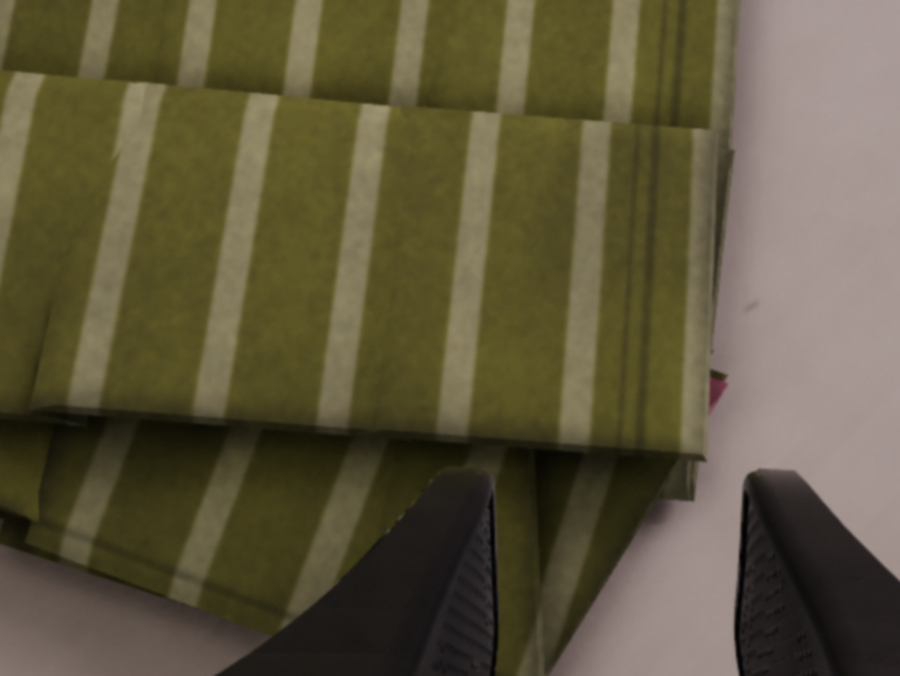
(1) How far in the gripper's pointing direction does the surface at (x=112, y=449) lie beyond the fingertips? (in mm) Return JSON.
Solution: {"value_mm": 92}
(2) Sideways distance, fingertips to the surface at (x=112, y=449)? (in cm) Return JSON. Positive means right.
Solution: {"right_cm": -11.0}
